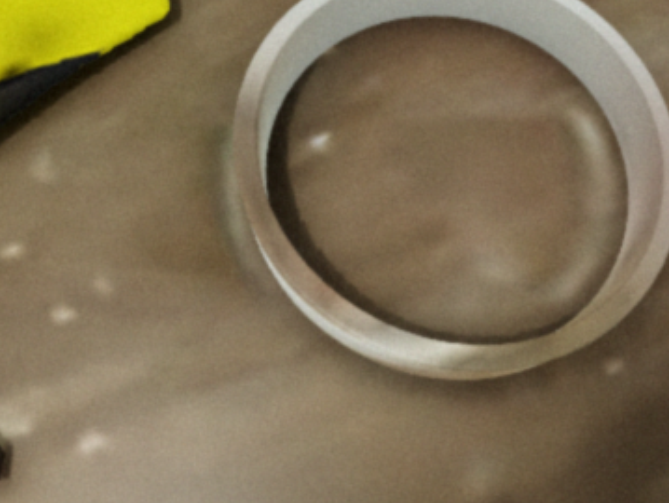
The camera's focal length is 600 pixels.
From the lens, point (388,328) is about 10.0cm away.
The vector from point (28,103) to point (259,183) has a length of 7.0cm.
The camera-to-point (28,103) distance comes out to 13.1cm.
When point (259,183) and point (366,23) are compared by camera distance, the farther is point (366,23).
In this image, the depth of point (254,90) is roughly 11.4cm.
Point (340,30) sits 13.4cm from the camera.
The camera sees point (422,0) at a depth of 13.5cm.
